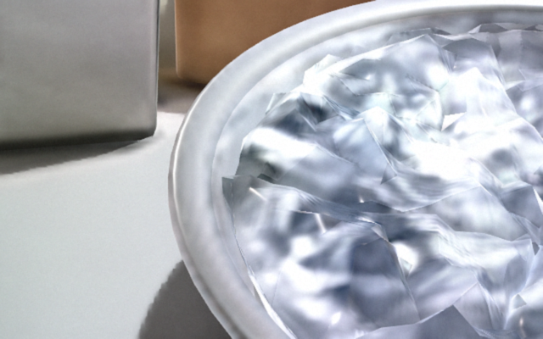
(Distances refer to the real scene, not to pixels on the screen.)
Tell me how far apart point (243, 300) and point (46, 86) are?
0.617 ft

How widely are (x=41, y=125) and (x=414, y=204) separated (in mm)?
175

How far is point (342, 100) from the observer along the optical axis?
367 millimetres

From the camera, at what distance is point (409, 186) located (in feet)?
1.098

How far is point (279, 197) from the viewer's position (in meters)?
0.310

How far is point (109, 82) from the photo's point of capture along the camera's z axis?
43.3 centimetres

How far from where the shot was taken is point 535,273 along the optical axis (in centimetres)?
31.7

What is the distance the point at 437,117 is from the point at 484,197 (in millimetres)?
47

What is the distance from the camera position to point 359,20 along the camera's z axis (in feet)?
1.306

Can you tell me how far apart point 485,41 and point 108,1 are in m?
0.141

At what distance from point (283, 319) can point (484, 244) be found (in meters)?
0.074

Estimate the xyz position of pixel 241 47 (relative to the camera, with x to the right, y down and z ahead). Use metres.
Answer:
(-0.013, -0.053, 0.475)

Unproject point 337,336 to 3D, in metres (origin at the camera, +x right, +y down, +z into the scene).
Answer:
(0.016, 0.042, 0.273)

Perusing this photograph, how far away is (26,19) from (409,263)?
18.3 centimetres

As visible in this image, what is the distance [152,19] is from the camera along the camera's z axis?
42.4 cm

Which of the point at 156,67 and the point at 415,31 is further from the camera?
the point at 156,67

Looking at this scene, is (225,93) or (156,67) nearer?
(225,93)

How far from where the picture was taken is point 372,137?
33.4 cm

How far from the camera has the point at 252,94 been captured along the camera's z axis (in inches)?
14.10

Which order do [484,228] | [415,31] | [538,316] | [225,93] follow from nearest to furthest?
[538,316] → [484,228] → [225,93] → [415,31]

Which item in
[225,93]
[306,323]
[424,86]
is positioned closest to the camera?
[306,323]

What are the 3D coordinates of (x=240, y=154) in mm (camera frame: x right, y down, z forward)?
(-10, -5, 339)

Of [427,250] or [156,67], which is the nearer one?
[427,250]
